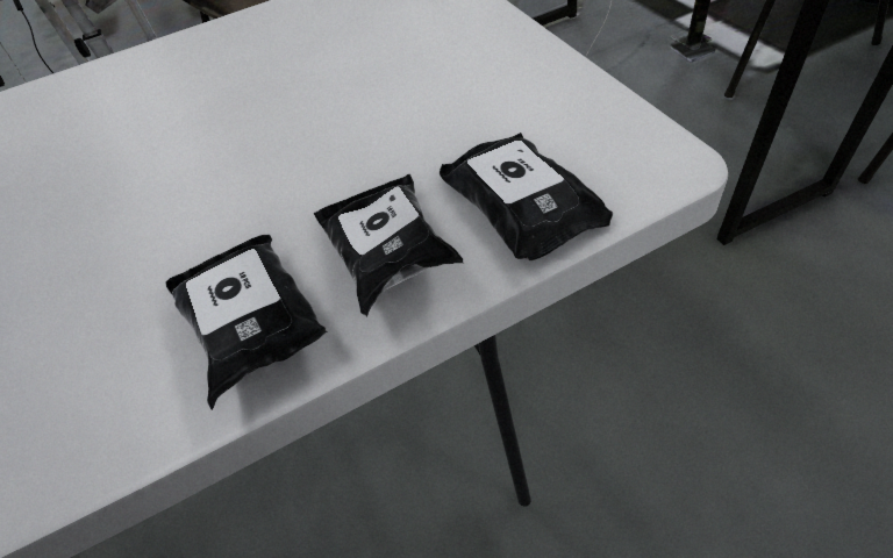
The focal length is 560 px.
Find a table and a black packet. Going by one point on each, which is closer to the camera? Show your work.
Table: at (97, 40), depth ≈ 126.6 cm
Black packet: at (497, 181), depth ≈ 44.0 cm
Comparison: 44.0 < 126.6
Closer: black packet
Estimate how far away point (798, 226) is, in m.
1.361
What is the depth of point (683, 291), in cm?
128.7
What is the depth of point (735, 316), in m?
1.228
